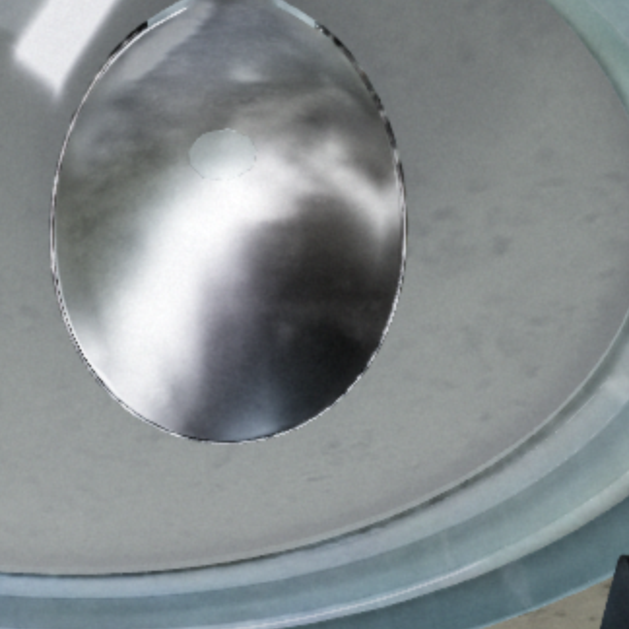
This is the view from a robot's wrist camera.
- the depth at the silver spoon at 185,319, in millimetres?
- Roughly 168 mm.
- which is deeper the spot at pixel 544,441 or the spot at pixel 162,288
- The spot at pixel 544,441.
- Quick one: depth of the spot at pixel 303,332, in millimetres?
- Roughly 169 mm.
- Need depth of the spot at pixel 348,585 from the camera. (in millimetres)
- Roughly 230 mm.
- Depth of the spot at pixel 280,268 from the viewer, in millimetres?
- Roughly 166 mm.
